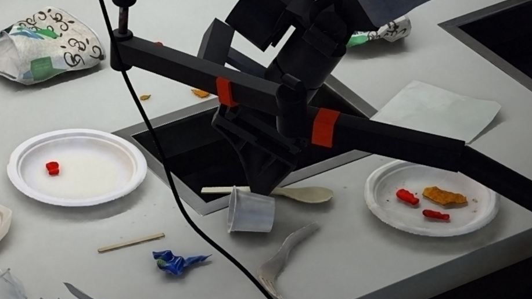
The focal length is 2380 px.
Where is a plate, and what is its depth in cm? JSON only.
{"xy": [107, 166], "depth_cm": 262.1}
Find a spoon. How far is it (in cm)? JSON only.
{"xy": [317, 197], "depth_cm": 259.0}
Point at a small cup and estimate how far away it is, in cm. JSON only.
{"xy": [261, 212], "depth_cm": 251.1}
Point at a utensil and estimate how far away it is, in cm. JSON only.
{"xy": [265, 272], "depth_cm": 247.2}
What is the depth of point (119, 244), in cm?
250.5
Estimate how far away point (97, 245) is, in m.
2.506
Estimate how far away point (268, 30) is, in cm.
245.3
